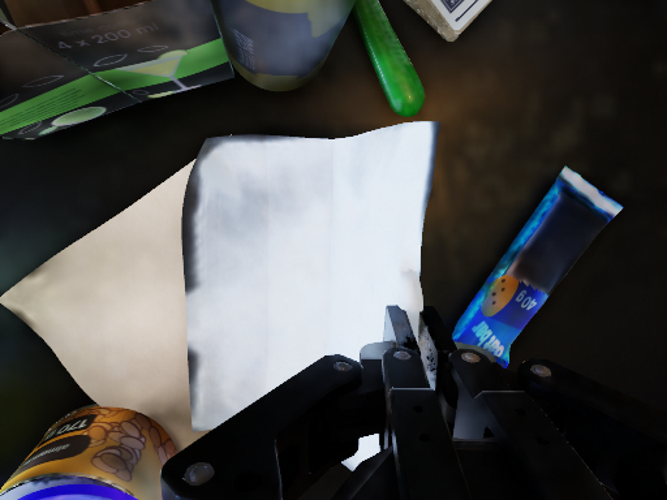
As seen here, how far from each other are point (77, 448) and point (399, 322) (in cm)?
18.4

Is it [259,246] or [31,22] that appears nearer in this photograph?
[31,22]

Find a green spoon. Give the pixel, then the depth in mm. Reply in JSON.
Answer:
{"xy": [387, 50], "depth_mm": 236}

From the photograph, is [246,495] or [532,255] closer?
[246,495]

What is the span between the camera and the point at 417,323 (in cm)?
16.0

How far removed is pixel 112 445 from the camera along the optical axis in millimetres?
221

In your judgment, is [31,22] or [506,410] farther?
[31,22]

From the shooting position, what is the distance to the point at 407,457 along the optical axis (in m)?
0.08

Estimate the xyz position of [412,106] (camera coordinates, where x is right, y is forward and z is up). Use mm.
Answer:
(46, 245, 85)

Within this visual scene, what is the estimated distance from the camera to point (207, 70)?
0.20 meters

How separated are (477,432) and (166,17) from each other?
15.3 cm

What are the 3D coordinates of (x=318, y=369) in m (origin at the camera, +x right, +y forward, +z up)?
(-0.004, 0.116, -0.033)

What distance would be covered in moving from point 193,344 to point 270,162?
0.11 metres

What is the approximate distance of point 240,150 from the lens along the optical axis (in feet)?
0.74

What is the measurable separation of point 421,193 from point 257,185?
0.10 meters

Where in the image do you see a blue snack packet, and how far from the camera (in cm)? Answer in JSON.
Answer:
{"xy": [554, 250], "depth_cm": 26.7}

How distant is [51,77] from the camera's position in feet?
0.50

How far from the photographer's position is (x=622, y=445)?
100 millimetres

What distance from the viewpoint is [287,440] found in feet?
0.32
